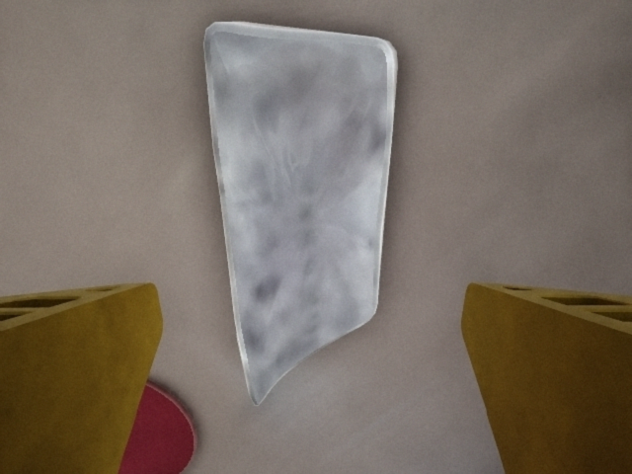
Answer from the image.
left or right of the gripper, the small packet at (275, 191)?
Left
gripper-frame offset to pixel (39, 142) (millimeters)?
96 mm left, 31 mm up, 52 mm forward
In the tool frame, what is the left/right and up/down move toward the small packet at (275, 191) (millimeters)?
12 mm left, 20 mm up
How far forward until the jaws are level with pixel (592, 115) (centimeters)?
5.6 cm
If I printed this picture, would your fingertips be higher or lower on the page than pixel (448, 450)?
Higher
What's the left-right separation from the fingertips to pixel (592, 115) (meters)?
0.098 m right
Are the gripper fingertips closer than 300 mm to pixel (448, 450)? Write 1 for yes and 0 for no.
1
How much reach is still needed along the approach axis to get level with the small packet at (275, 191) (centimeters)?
2.9 cm
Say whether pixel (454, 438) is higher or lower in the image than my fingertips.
Lower
